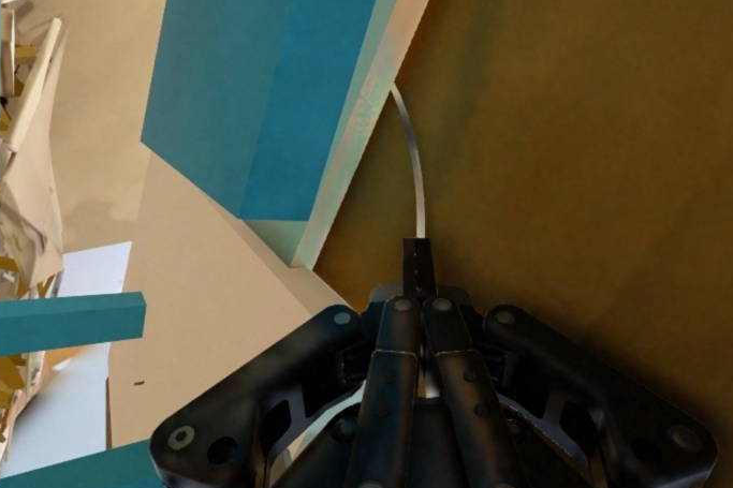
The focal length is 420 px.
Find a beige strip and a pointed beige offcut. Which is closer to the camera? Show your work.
Beige strip: pixel (34, 91), depth ≈ 96.5 cm
Pointed beige offcut: pixel (38, 226), depth ≈ 108.0 cm
Comparison: 96.5 < 108.0
Closer to the camera: beige strip
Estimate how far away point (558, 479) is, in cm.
8.6
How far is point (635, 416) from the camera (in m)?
0.095
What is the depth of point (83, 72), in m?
1.215
